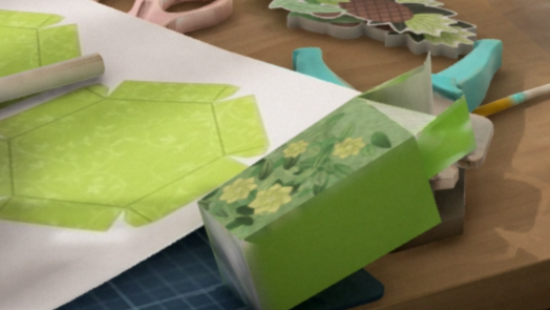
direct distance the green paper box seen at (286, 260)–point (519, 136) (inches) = 8.2
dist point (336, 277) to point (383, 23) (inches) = 10.7
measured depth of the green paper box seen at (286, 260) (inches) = 33.2
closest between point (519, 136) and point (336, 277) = point (336, 277)
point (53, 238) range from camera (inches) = 35.5
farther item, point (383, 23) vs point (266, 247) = point (383, 23)
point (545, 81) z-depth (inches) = 42.1
